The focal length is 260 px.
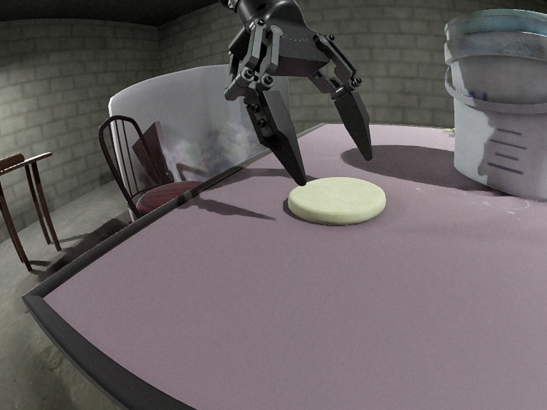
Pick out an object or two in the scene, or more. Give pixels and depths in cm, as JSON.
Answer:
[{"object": "pale dough round", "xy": [313, 197], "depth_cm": 18.2}, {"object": "red chair", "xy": [147, 203], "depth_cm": 106.6}]

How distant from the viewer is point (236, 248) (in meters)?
0.146

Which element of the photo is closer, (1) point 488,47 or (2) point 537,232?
(2) point 537,232

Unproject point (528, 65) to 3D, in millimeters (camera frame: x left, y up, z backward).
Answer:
(-220, 121, -121)

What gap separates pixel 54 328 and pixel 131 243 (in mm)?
85

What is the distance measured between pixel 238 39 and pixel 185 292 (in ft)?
0.517

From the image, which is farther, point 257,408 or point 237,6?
point 237,6

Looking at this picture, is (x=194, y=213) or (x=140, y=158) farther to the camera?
(x=140, y=158)

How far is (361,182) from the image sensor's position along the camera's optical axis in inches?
8.07

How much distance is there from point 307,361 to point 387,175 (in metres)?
0.224

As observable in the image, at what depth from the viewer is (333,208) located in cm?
16.2

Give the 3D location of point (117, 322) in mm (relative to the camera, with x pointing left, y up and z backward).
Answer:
(68, -52, -91)

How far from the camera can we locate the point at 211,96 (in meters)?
1.247

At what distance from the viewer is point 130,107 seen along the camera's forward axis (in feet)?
4.392

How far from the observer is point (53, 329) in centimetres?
7.9

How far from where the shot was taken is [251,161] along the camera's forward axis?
1.134ft

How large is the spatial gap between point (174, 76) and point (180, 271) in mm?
1405

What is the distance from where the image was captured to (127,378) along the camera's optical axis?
0.064 m
